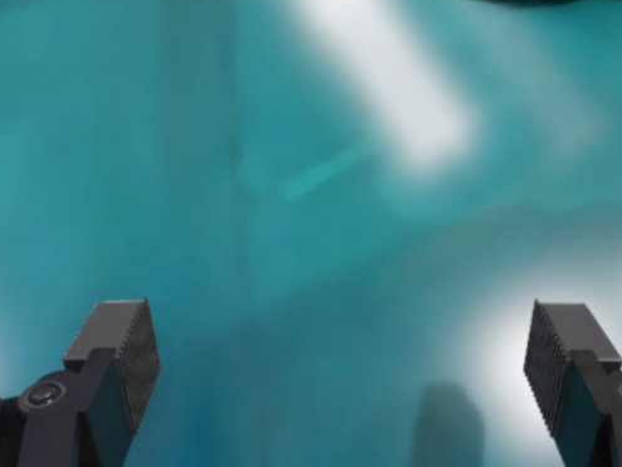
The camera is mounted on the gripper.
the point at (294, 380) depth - 147mm.
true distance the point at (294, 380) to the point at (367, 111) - 79mm.
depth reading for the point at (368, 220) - 163mm.
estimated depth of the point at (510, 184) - 166mm.
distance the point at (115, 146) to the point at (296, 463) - 98mm.
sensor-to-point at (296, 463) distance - 139mm.
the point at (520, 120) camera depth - 174mm.
